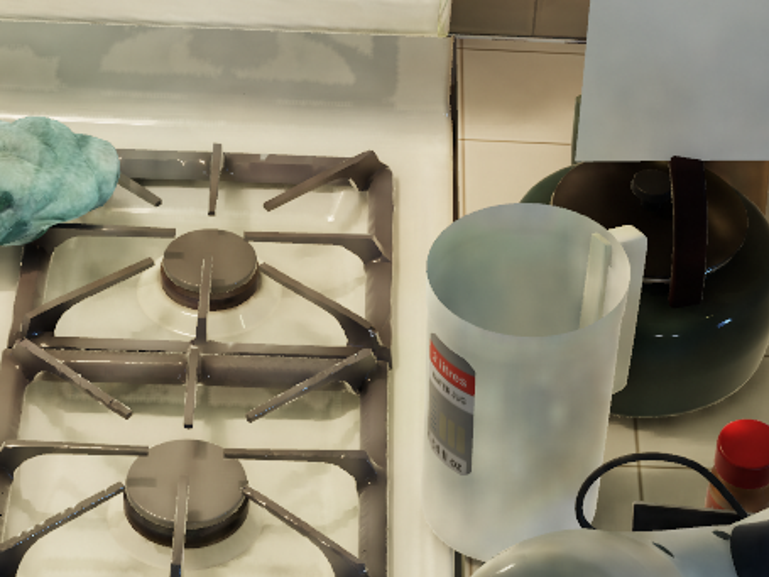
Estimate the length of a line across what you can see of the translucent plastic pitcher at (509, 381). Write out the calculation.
True size ≈ 11.7 cm
Edges: (426, 370), (611, 396)
Size in the image = √((611 - 426)² + (396 - 370)²) = 187 px
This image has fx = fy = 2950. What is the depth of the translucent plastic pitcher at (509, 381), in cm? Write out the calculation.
Distance from the camera = focal length · true size / size in the image = 2950 · 11.7 / 187 = 184.6 cm
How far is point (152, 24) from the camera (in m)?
2.139
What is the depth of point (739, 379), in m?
2.017
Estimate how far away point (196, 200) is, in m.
2.201
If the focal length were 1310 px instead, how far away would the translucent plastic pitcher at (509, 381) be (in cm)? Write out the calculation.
Distance from the camera = focal length · true size / size in the image = 1310 · 11.7 / 187 = 82.0 cm
